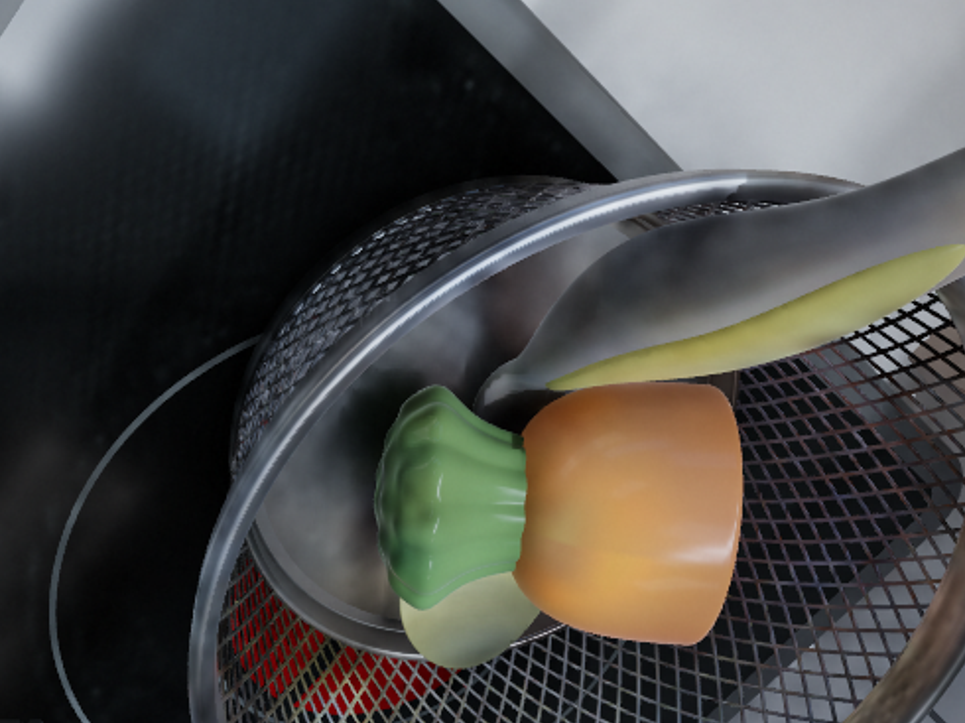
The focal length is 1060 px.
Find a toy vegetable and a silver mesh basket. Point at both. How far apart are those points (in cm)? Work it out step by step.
Toy vegetable: at (666, 513), depth ~ 13.3 cm
Silver mesh basket: at (343, 385), depth ~ 9.9 cm
Gap in the image plane ~ 4.3 cm
Depth gap = 13.3 - 9.9 = 3.4 cm
Straight-line distance = sqrt(gap in the image plane**2 + depth gap**2) = sqrt(4.3**2 + 3.4**2) = 5.5 cm
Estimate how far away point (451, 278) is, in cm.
9.6
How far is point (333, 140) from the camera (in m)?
0.14
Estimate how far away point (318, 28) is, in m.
0.13
